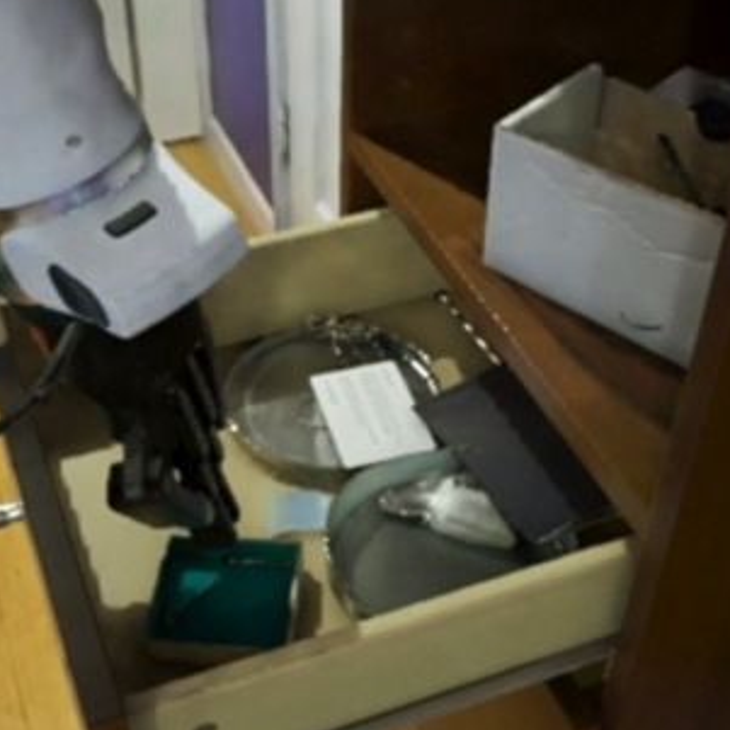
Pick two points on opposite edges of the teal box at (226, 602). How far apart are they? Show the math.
Real span ≈ 7.6 cm
Edge pixels: (153, 596), (298, 608)
Apparent span = sqrt((298 - 153)^2 + (608 - 596)^2) = 145 px
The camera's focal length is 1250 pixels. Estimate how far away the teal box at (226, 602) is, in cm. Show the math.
Depth = focal length * real span / apparent span = 1250 * 7.6 / 145 = 65.5 cm
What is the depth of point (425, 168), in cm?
71.7
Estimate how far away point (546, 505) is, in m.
0.649
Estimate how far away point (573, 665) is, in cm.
59.3
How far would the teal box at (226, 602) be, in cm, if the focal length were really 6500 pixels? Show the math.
Depth = focal length * real span / apparent span = 6500 * 7.6 / 145 = 340.7 cm
